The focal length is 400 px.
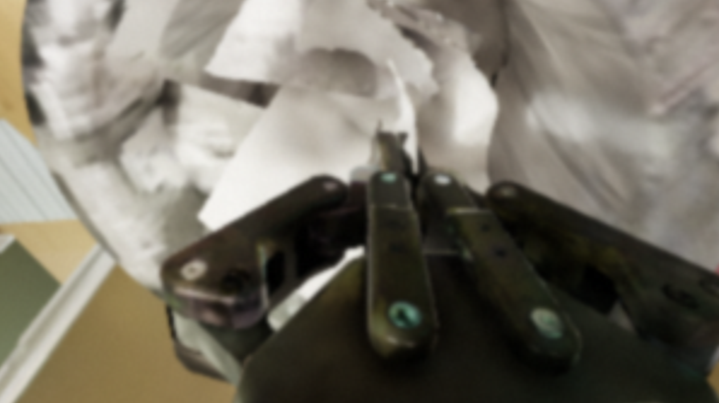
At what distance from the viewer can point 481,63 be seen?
0.258 meters

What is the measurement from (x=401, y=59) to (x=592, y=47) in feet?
0.228

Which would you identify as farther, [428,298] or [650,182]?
[650,182]

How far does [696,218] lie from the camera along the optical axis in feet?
0.509

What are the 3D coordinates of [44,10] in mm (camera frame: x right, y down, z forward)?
(-109, -66, 121)

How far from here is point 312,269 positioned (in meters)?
0.123

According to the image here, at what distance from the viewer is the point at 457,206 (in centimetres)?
11.6

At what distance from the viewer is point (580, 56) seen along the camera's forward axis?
0.523ft

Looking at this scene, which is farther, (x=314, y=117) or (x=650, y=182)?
(x=314, y=117)

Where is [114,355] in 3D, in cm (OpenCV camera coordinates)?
(-55.9, 34.2, 91.6)

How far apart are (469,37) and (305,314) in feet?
0.358

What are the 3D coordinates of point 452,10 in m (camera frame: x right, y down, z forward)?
(0.054, -0.114, 0.230)

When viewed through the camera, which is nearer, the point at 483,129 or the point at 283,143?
the point at 483,129

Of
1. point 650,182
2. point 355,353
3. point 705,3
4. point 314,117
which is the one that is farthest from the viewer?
point 314,117

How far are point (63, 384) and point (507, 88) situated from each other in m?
1.080

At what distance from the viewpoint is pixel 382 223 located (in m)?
0.099

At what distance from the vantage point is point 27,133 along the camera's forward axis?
4.960ft

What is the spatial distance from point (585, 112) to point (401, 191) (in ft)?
0.371

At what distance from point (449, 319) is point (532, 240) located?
0.057m

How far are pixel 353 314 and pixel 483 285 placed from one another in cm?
2.8

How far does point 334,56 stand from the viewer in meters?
0.148

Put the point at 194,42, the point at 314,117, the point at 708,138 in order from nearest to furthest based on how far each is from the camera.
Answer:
the point at 708,138 → the point at 314,117 → the point at 194,42

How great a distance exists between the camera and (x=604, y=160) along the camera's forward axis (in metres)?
0.179
